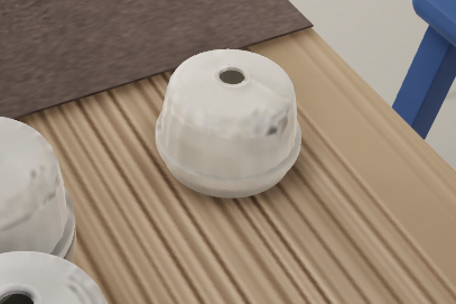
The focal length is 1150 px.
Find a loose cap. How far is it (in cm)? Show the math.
Location: (208, 147)
Edges: (228, 49), (228, 198)
Span in the image = 198 - 49 = 149 px
True span ≈ 5.0 cm
Distance = focal length · true span / span in the image = 1150 · 5.0 / 149 = 38.6 cm
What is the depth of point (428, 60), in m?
0.936
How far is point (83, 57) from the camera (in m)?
0.427
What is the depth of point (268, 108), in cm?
36.5
